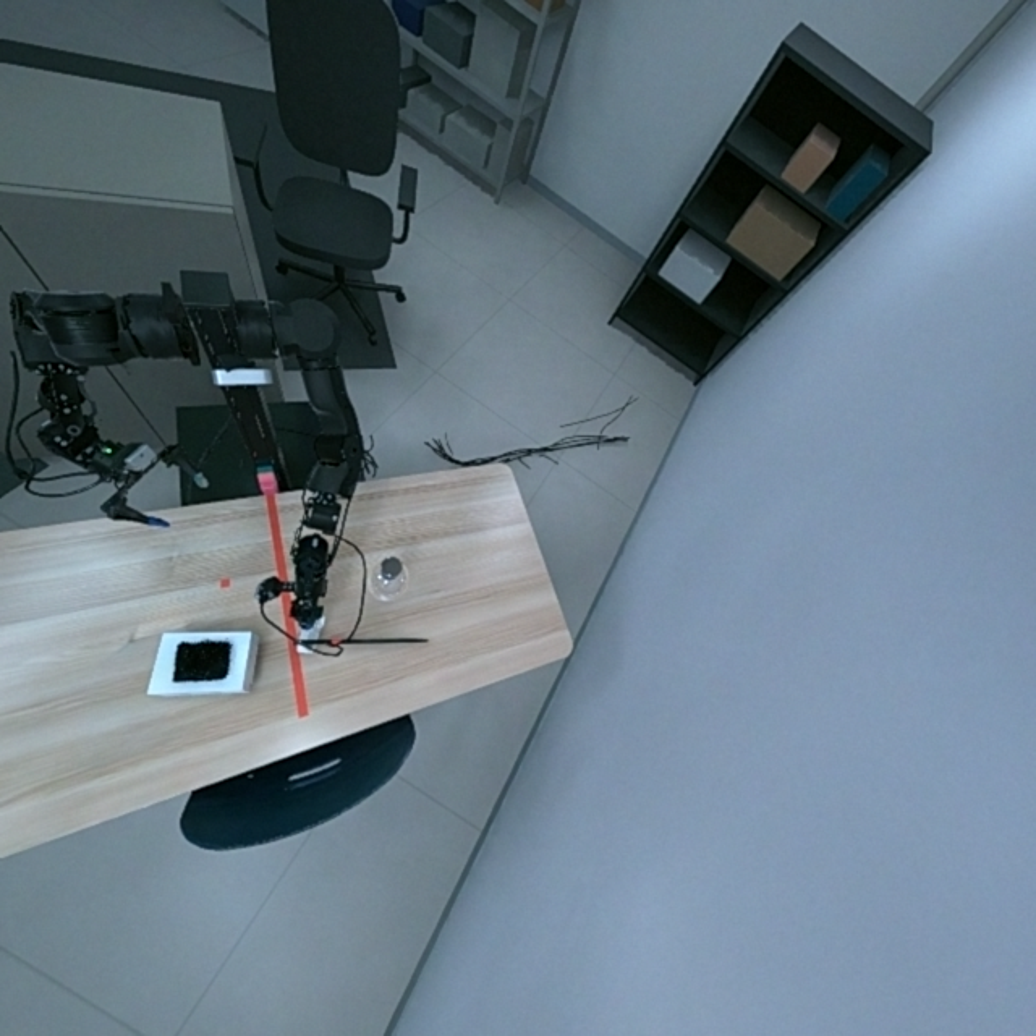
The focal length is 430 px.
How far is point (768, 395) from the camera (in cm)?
171.9
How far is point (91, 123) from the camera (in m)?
1.00
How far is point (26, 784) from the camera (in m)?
0.77
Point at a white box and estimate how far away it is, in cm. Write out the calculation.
Location: (164, 666)
Opposite edges: (202, 633), (203, 694)
Apparent size = sqrt((203 - 202)**2 + (694 - 633)**2) = 61 px
Real size ~ 11.7 cm
Distance from the camera = focal length * real size / apparent size = 430 * 11.7 / 61 = 82.5 cm
